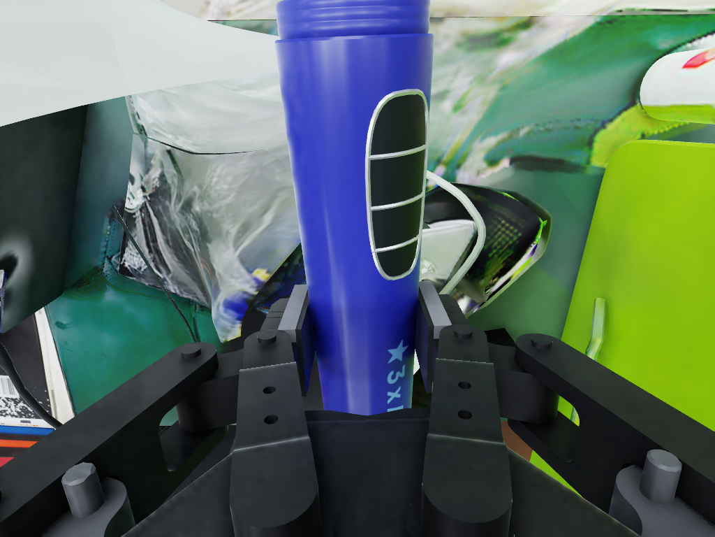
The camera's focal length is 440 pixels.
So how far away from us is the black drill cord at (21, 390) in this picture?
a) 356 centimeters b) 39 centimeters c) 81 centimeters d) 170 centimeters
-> b)
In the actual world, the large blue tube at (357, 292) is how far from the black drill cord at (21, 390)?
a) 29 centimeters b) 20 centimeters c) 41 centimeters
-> c)
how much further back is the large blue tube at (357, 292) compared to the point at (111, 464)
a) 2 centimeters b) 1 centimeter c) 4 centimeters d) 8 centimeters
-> c)
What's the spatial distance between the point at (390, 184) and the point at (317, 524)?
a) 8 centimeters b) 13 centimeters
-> a)
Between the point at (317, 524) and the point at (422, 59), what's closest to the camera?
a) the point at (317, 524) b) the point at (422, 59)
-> a)
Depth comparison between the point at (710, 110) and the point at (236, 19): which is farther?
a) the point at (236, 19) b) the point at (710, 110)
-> a)
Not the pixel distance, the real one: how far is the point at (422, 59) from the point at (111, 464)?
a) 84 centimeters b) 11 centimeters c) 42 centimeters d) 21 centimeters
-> b)
